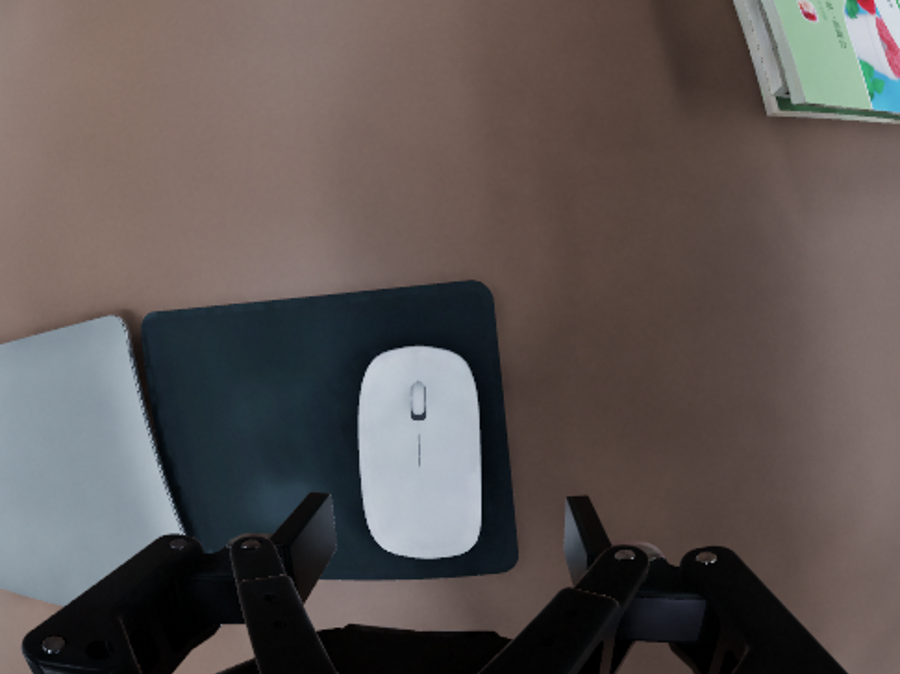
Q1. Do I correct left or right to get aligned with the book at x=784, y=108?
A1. right

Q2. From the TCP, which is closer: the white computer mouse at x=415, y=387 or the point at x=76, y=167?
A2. the white computer mouse at x=415, y=387

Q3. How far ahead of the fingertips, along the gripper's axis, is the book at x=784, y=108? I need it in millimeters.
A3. 83 millimetres

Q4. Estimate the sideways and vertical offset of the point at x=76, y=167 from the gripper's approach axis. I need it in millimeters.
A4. left 261 millimetres, then up 154 millimetres

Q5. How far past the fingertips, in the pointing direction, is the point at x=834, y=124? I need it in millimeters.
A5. 102 millimetres

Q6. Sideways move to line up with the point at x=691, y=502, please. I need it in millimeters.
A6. right 130 millimetres

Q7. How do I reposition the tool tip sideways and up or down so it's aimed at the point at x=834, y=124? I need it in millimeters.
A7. right 244 millimetres, then up 181 millimetres

